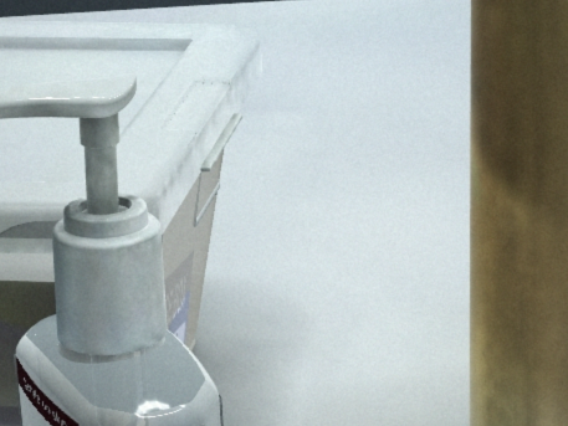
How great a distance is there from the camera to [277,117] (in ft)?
3.36

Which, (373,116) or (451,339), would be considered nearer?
(451,339)

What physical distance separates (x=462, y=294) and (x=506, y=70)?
261mm

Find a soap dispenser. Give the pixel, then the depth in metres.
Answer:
[102, 425], 0.473 metres

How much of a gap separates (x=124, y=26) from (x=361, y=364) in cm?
15.5

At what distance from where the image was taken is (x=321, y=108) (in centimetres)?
103.6

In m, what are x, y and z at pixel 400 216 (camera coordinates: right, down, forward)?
(0.052, 0.002, 0.883)

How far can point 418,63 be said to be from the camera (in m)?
1.11

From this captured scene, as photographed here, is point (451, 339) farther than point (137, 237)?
Yes

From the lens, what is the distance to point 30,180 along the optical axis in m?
0.60

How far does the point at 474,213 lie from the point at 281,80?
514mm

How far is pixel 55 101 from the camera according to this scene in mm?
468

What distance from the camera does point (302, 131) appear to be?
1002mm

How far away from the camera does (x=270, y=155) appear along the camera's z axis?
3.172 ft

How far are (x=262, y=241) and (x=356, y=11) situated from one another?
1.271 feet

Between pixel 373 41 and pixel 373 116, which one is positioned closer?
pixel 373 116

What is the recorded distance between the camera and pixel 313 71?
43.32 inches

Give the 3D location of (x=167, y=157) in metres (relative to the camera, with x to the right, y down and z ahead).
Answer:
(-0.035, -0.017, 0.602)
